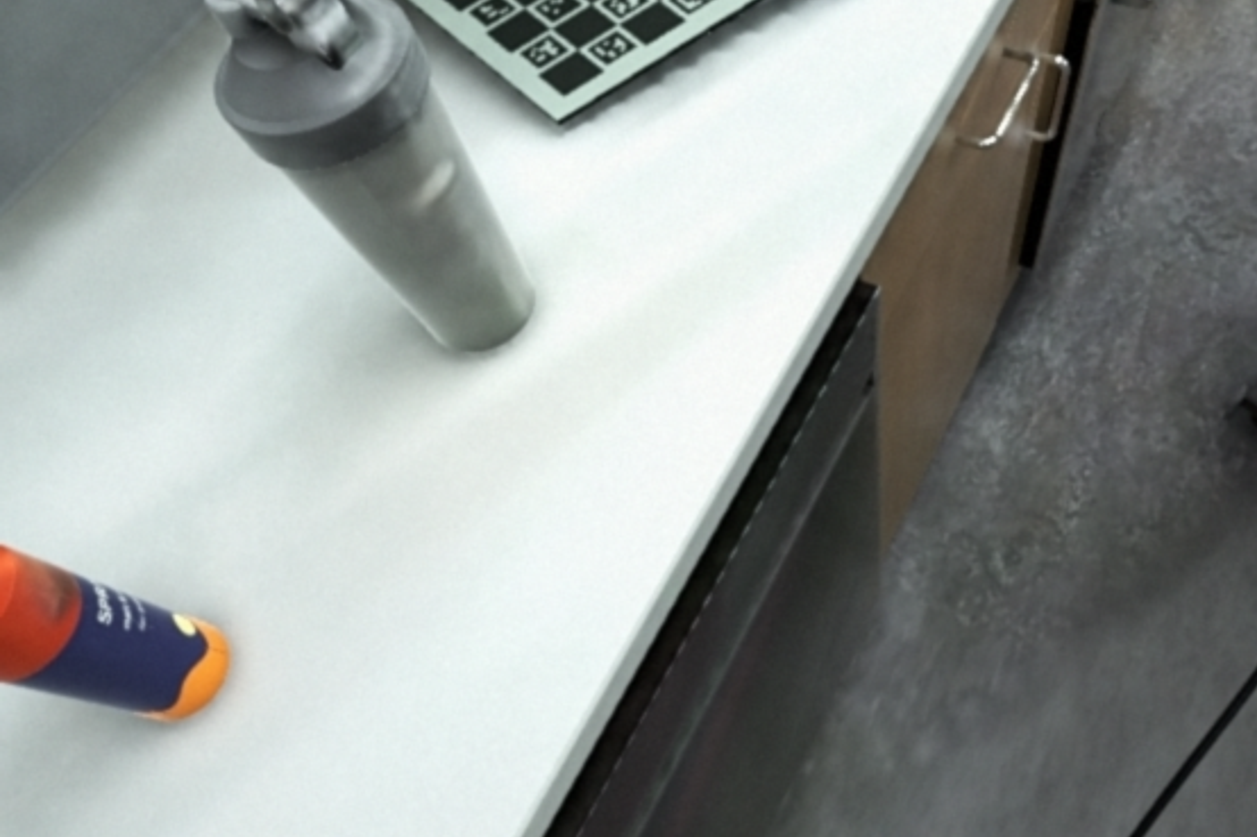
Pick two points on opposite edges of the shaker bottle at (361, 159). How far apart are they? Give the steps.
Physical size ≈ 8.2 cm
Edges: (313, 207), (435, 87)
Size in the image = √((435 - 313)² + (207 - 87)²) = 171 px
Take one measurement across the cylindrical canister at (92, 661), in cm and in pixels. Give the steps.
Physical size ≈ 5.1 cm
Edges: (78, 700), (120, 592)
Size in the image = √((120 - 78)² + (700 - 592)²) = 116 px
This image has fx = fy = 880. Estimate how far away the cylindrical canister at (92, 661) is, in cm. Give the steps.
Depth = focal length × physical size / size in the image = 880 × 5.1 / 116 = 38.7 cm
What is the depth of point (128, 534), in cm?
52.2
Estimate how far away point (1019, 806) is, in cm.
117.2
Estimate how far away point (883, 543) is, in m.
1.190
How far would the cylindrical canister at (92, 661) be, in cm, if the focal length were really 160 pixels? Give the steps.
Depth = focal length × physical size / size in the image = 160 × 5.1 / 116 = 7.0 cm
